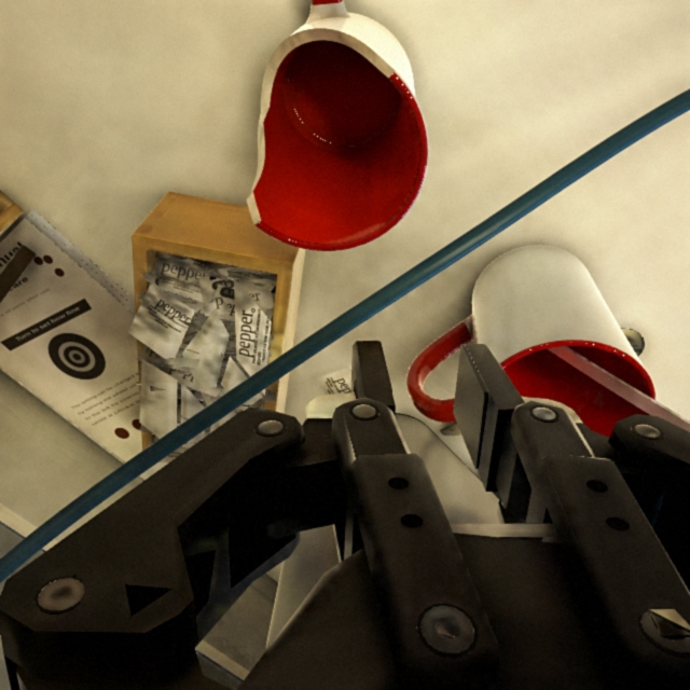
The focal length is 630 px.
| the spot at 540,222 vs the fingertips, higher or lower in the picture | Higher. |
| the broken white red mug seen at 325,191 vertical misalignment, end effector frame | Up 2cm. |
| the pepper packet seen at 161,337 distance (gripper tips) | 23cm. |
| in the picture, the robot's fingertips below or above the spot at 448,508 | Above. |
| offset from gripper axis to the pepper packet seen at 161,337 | Left 12cm, down 7cm. |
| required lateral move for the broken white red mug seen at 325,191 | Left. |
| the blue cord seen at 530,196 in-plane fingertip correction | Right 7cm, up 3cm. |
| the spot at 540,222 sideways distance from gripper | Right 11cm. |
